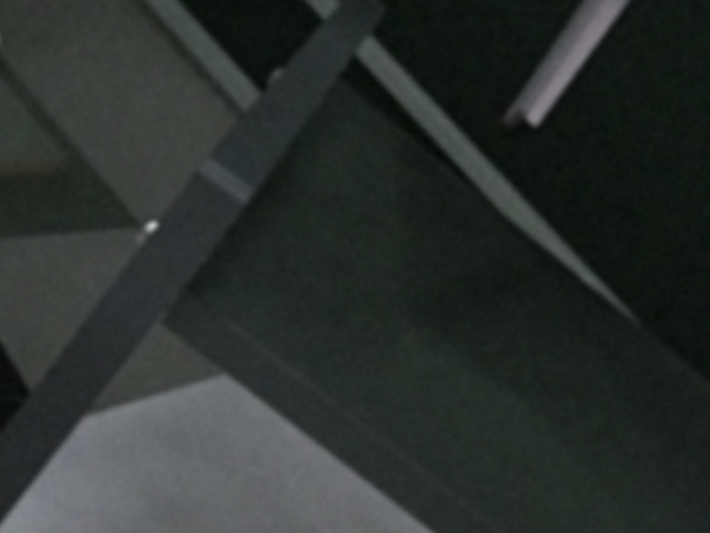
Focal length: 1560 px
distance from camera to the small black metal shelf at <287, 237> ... 17.8 inches
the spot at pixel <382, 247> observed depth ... 19.4 inches
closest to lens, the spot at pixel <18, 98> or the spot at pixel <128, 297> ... the spot at pixel <128, 297>
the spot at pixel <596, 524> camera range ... 17.6 inches
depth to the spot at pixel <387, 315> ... 18.1 inches
